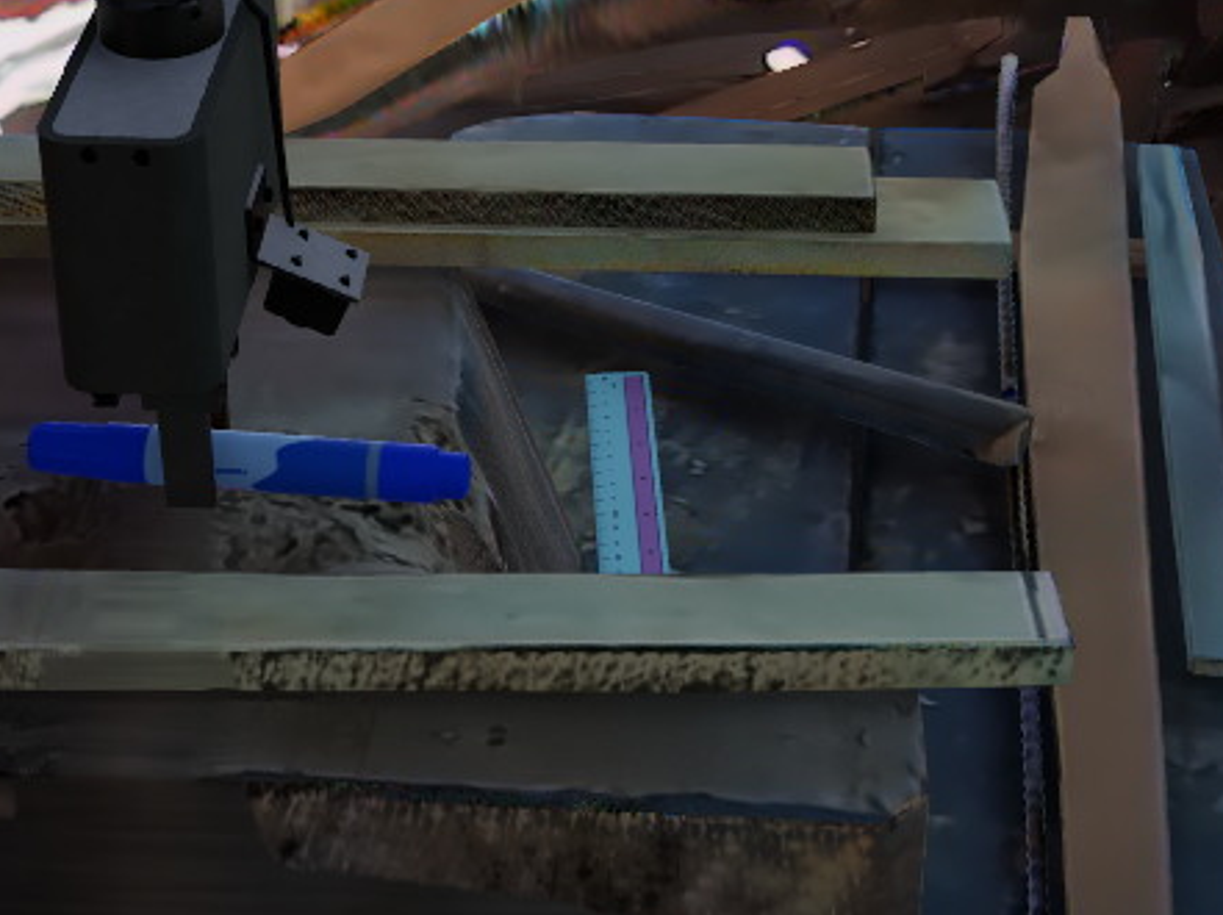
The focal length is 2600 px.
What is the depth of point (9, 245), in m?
0.980
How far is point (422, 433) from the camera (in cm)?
89.6
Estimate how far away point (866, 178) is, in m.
0.974
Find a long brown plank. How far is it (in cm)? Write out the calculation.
Location: (1074, 431)
Endpoints: (1032, 498), (1147, 490)
Size in pixels = sqrt((1147 - 1032)**2 + (498 - 490)**2) = 115 px
Actual size ~ 4.9 cm
Depth = focal length * actual size / size in pixels = 2600 * 4.9 / 115 = 110.8 cm
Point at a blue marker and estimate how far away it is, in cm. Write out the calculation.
Location: (270, 450)
Endpoints: (213, 458), (470, 477)
Size in pixels = sqrt((470 - 213)**2 + (477 - 458)**2) = 258 px
Actual size ~ 8.2 cm
Depth = focal length * actual size / size in pixels = 2600 * 8.2 / 258 = 82.6 cm
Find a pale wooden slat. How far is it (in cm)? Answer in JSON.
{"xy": [833, 184], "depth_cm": 97.0}
